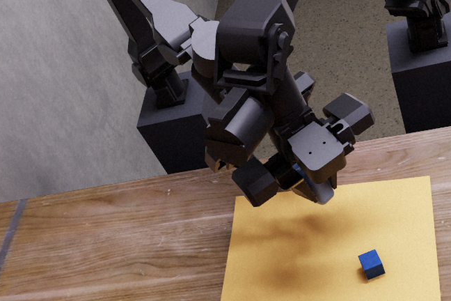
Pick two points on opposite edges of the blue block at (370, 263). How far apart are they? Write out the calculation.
Real size ≈ 3.4 cm
Edges: (366, 252), (376, 276)
Size in the image = sqrt((376 - 366)^2 + (276 - 252)^2) = 26 px
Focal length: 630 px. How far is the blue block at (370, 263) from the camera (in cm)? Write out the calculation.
Distance from the camera = focal length * real size / size in the image = 630 * 3.4 / 26 = 82.4 cm
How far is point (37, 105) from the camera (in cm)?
165.2
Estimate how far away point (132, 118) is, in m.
2.11
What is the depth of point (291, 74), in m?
0.71
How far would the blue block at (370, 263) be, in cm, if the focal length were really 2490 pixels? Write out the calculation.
Distance from the camera = focal length * real size / size in the image = 2490 * 3.4 / 26 = 325.6 cm
